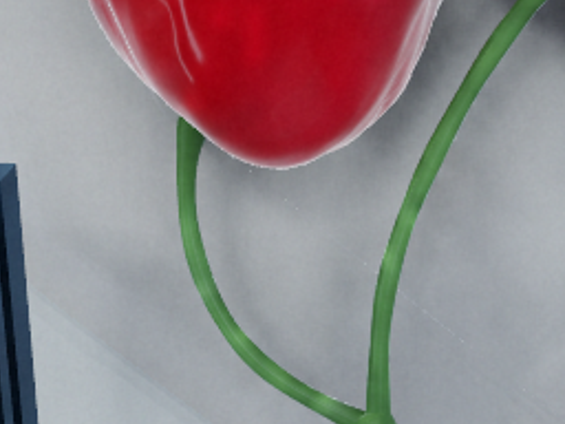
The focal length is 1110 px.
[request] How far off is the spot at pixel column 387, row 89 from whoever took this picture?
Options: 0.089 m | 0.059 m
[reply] 0.089 m
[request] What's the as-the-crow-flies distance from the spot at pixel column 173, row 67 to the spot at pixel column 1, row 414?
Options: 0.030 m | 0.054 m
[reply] 0.030 m
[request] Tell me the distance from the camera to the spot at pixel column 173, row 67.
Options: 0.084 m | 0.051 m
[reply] 0.084 m
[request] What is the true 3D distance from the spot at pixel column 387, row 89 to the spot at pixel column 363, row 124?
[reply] 0.003 m
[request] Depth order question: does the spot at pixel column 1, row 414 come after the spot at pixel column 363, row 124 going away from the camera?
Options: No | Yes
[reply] No
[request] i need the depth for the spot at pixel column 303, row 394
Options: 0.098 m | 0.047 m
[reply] 0.098 m
